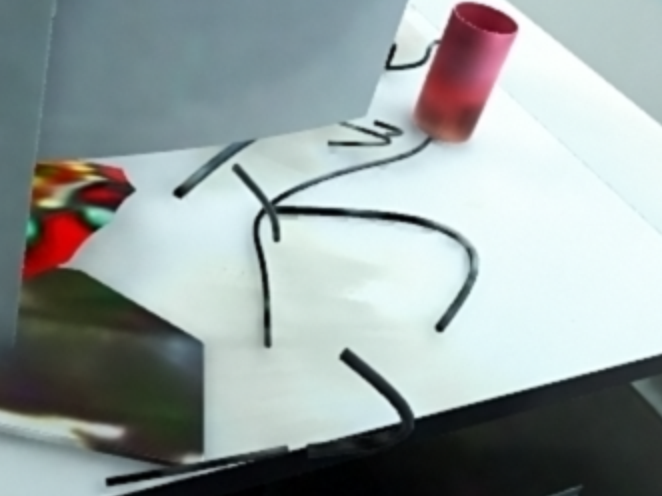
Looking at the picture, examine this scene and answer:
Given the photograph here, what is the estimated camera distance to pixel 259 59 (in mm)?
574

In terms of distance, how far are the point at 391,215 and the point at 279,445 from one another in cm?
26.8

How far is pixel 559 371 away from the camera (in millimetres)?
718

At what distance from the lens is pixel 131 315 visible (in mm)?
625

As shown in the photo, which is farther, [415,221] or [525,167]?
[525,167]

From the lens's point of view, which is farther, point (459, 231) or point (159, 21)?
point (459, 231)

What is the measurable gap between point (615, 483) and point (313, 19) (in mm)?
733

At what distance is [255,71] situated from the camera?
0.578 metres

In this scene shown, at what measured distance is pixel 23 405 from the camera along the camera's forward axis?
1.791 ft

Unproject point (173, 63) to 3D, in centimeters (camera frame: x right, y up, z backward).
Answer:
(-8.9, 10.4, -54.3)

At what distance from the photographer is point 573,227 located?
87.7cm

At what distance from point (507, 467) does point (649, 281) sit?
474 mm

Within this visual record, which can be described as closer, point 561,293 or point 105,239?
point 105,239

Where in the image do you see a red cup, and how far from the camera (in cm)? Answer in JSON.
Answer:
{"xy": [453, 115], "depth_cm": 90.8}

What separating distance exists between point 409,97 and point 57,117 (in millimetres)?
512

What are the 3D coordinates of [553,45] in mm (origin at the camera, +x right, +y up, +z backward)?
(344, 316, -1529)

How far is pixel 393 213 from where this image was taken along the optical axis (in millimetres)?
801

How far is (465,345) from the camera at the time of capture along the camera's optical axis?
71.0 centimetres
